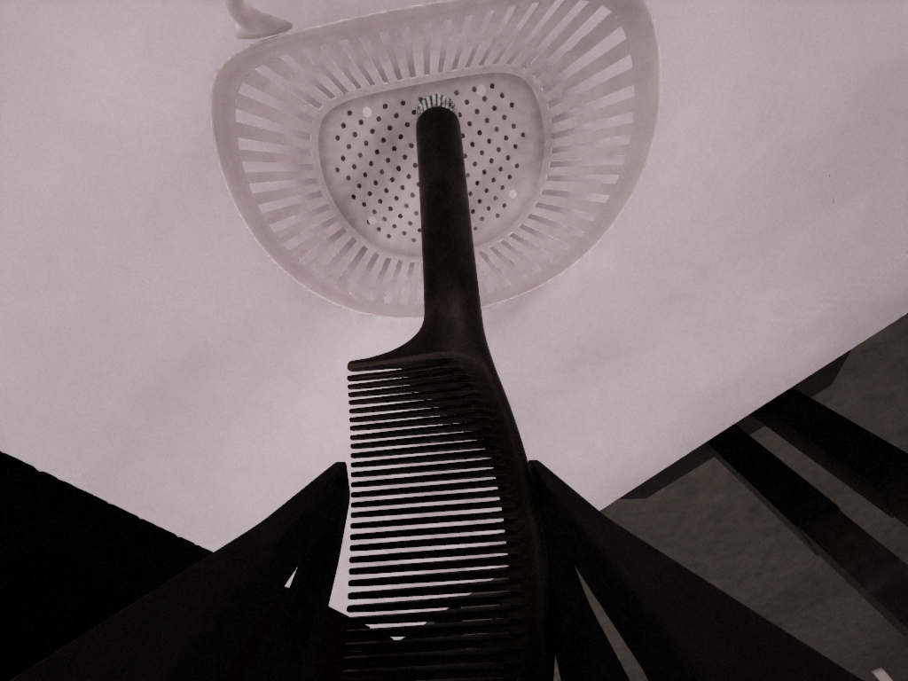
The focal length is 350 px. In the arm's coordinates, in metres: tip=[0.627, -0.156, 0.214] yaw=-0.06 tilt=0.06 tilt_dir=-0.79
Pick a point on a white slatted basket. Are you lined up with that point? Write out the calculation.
White slatted basket: at (363, 105)
Where the gripper would land: (430, 313)
Gap right in the image ≈ -0.033 m
Gap up in the image ≈ 0.114 m
Image right, in the arm's axes = (cos(yaw), sin(yaw)) = (cos(-0.06), sin(-0.06)) = (0.998, -0.060)
Image up, in the arm's axes = (-sin(yaw), cos(yaw)) = (0.060, 0.998)
Move = gap right × image right + gap up × image up = -0.033 × (0.998, -0.060) + 0.114 × (0.060, 0.998) = (-0.026, 0.116) m
New position = tip + move = (0.627, -0.156) + (-0.026, 0.116) = (0.601, -0.040) m
Distance to move = √((-0.026)² + 0.116²) = 0.119 m
Lined up (within 0.02 m)? 0.119 ≥ 0.02, so no
